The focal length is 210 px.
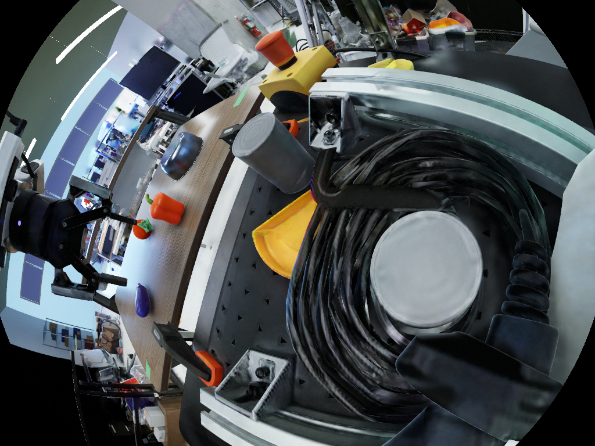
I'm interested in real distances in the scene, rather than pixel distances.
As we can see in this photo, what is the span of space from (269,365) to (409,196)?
151mm

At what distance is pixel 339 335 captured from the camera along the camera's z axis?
0.300 feet

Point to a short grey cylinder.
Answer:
(429, 261)

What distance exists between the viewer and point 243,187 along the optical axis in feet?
0.839

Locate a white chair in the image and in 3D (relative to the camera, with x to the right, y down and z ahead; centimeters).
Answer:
[218,81], at (-71.9, -129.1, 157.5)

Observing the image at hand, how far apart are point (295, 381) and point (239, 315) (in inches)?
3.09

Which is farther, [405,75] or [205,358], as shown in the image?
[205,358]

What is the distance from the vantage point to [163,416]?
2.695ft

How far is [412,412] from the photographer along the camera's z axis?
0.210ft

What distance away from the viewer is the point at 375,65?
0.195m

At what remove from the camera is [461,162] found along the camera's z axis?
3.44 inches

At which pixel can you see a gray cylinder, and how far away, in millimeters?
[294, 171], 168 millimeters

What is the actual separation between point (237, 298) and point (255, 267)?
3.4 cm

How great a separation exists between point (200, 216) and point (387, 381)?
0.304m

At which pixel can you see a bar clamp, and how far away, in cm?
(190,361), 16.5 cm

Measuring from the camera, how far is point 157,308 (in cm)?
29.4

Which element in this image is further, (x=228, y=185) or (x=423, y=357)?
(x=228, y=185)

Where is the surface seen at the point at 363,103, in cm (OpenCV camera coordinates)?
(5.3, -9.5, 14.8)

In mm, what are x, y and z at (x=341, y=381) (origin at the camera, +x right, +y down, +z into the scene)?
(22, 80, 86)

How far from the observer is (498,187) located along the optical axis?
7.7 centimetres

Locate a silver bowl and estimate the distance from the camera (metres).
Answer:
[185, 147], 0.373 metres
